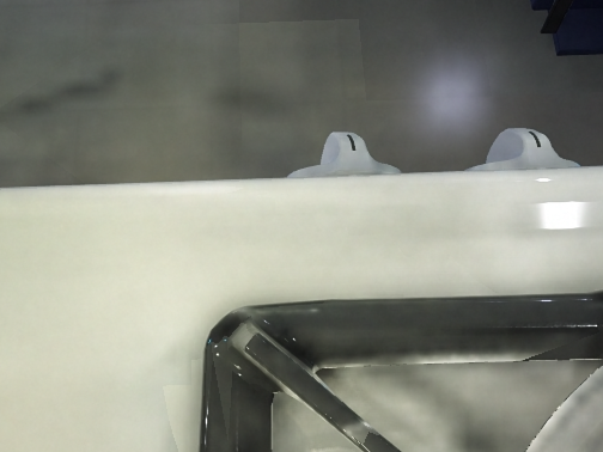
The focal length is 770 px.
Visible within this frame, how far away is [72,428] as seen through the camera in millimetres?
235

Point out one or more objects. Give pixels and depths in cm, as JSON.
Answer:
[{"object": "burner grate", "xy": [236, 365], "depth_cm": 23.4}]

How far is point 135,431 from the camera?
9.27 inches

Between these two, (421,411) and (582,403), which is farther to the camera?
(421,411)

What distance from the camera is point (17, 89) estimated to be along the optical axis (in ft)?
4.40

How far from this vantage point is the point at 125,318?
0.25 metres

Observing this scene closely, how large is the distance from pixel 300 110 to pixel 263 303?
3.630 ft

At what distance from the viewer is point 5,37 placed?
138.4cm

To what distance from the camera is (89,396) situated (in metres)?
0.24

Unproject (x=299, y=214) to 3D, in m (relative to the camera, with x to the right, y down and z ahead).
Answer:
(-0.001, -0.004, 0.259)

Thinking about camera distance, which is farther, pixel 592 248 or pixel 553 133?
pixel 553 133

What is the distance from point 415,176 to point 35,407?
0.476 feet

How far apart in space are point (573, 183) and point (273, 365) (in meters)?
0.12

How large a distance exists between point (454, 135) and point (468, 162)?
5.4 centimetres

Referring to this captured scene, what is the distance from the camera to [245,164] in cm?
129.2

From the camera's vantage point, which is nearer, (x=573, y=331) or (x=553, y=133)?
(x=573, y=331)

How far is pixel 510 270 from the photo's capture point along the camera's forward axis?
257mm

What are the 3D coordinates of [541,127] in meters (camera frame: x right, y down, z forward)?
(0.408, -0.168, 1.329)
